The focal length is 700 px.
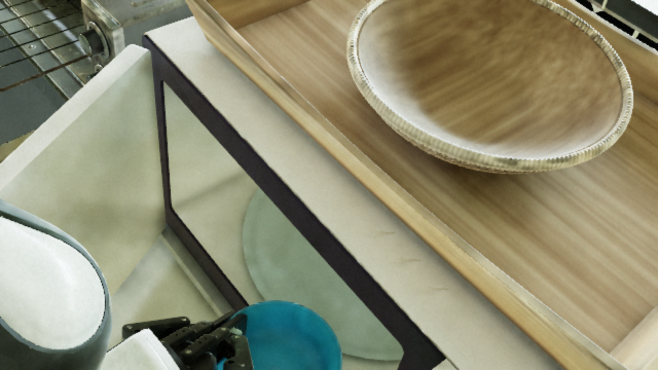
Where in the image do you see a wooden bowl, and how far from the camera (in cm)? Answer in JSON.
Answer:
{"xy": [481, 86], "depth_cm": 65.9}

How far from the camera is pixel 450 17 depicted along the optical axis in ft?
2.251

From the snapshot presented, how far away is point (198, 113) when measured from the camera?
2.136 feet

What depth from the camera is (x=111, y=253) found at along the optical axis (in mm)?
759

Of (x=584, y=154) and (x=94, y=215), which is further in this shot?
(x=94, y=215)

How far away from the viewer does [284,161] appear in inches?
23.20

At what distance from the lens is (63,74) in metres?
0.965

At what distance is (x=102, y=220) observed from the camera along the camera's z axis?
0.709 metres

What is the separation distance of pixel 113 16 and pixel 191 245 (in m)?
0.275

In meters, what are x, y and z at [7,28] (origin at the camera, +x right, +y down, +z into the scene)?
(-0.466, -0.227, 1.015)

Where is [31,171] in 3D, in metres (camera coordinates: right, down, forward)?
(-0.239, -0.011, 0.562)

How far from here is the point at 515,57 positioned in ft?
2.227

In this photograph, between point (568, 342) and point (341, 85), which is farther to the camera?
point (341, 85)

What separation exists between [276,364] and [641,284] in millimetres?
331

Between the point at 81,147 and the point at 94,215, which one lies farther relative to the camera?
the point at 94,215

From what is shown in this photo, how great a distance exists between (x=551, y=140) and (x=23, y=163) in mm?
437

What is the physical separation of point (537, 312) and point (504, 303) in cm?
4.0

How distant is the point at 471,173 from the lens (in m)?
0.600
